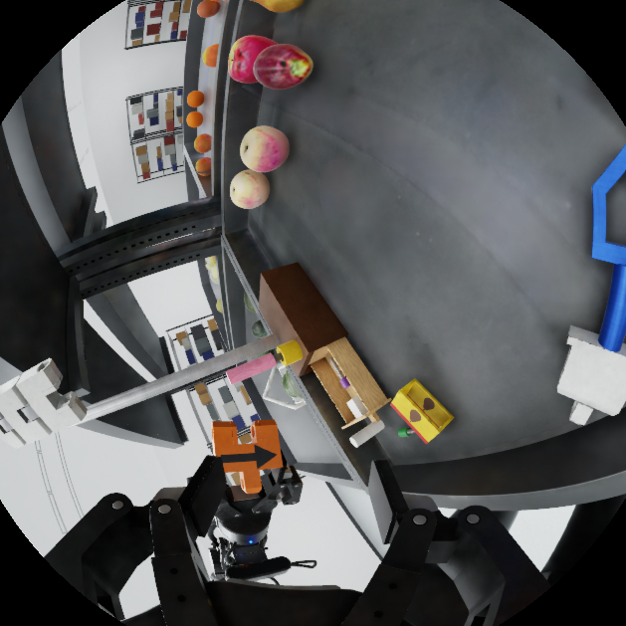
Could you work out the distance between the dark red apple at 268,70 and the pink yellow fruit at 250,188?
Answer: roughly 23.5 cm
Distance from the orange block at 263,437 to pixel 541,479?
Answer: I get 25.7 cm.
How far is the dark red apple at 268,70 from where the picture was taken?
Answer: It's 21.2 cm away.
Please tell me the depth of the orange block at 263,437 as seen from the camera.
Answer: Around 21.9 cm.
